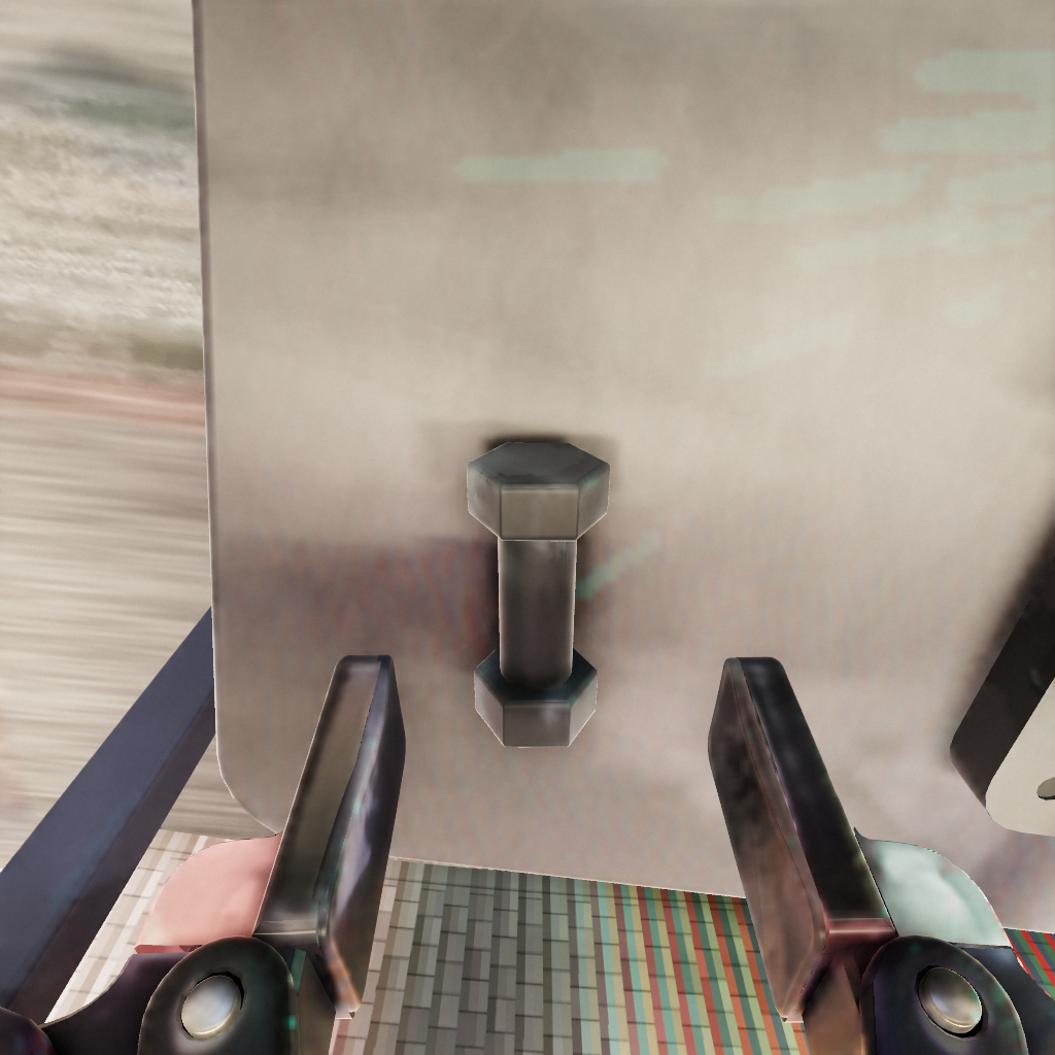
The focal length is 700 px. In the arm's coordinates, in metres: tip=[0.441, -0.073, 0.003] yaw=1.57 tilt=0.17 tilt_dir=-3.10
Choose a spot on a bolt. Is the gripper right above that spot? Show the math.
Bolt: pixel (555, 481)
Spot straight below the gripper: (555, 642)
Error right in the image ~ -0.001 m
Error up in the image ~ 0.030 m
Image right, in the arm's axes = (cos(yaw), sin(yaw)) = (cos(1.57), sin(1.57)) = (0.001, 1.000)
Image up, in the arm's axes = (-sin(yaw), cos(yaw)) = (-1.000, 0.001)
Move = error right * image right + error up * image up = -0.001 * (0.001, 1.000) + 0.030 * (-1.000, 0.001) = (-0.030, -0.001) m
New position = tip + move = (0.441, -0.073) + (-0.030, -0.001) = (0.411, -0.074) m
Length of the move = sqrt((-0.030)**2 + (-0.001)**2) = 0.030 m
Lined up (within 0.02 m)? 0.030 >= 0.02, so no
